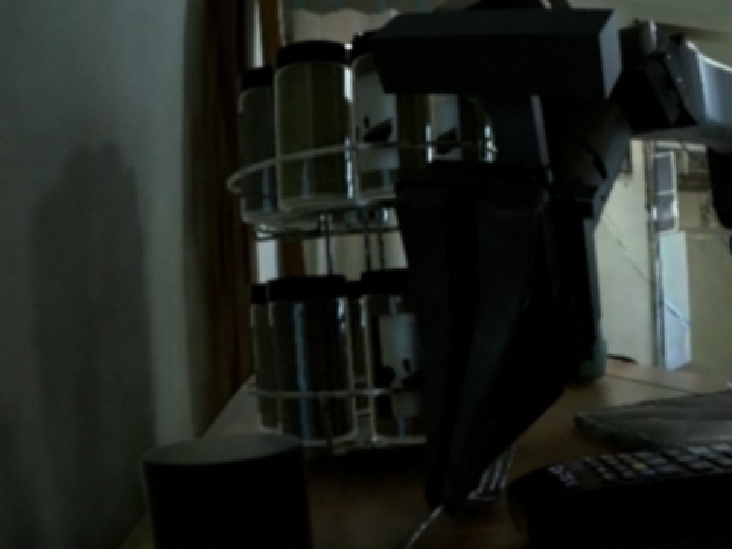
> i need the depth for the spot at x=728, y=507
A) 8 in B) 15 in
A
> Report the point-to-point distance between the black cylinder at x=235, y=522 and the seasoning rack at x=344, y=458.
A) 1 in B) 4 in C) 8 in D) 2 in
C
> What is the distance between the camera and the black cylinder at x=235, y=522?
A) 5 in B) 12 in C) 8 in
C
> Determine whether the spot at x=436, y=119 or the remote control at x=603, y=514 is closer to the camera.
A) the remote control at x=603, y=514 B) the spot at x=436, y=119
A
> The spot at x=195, y=502 and the remote control at x=603, y=514: distance?
A) 5 in B) 3 in
A
> Range to the seasoning rack at x=344, y=458?
A) 16 in B) 8 in
A
> Quick one: depth of the spot at x=502, y=310?
A) 19 in B) 5 in C) 3 in D) 10 in
D
> Tell me how far into the scene the spot at x=327, y=227 sits, measured from the camera.
A) 26 in B) 17 in
B
